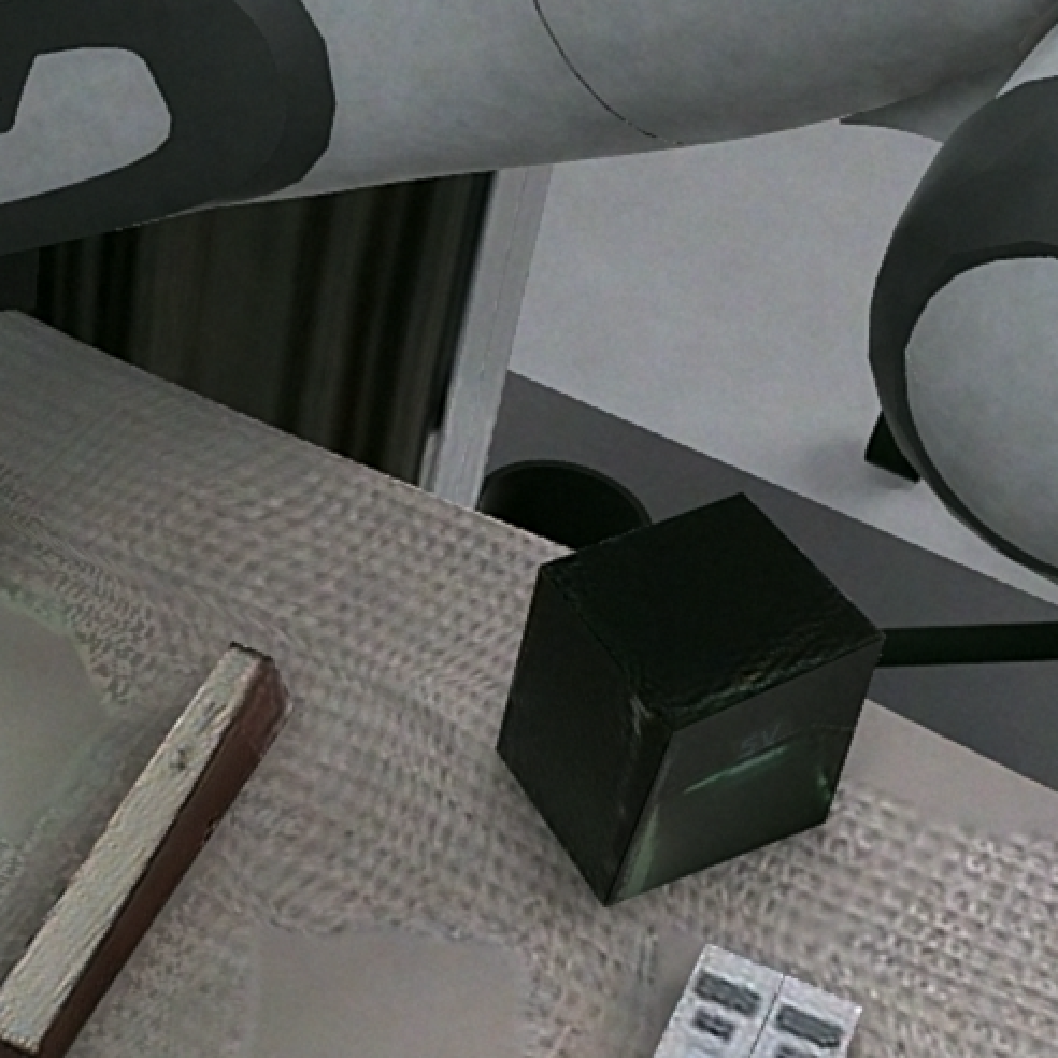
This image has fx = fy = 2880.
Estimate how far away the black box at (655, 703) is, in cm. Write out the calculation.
Actual size: about 14.9 cm
Endpoints: (503, 762), (871, 621)
Apparent size = sqrt((871 - 503)^2 + (762 - 621)^2) = 394 px
Distance from the camera = focal length * actual size / apparent size = 2880 * 14.9 / 394 = 108.9 cm
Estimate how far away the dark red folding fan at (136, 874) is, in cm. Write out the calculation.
Actual size: about 3.4 cm
Endpoints: (93, 845), (169, 897)
Apparent size = sqrt((169 - 93)^2 + (897 - 845)^2) = 92 px
Distance from the camera = focal length * actual size / apparent size = 2880 * 3.4 / 92 = 106.4 cm
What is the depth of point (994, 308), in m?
0.51
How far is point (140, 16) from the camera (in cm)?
63.1
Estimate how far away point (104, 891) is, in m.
0.99
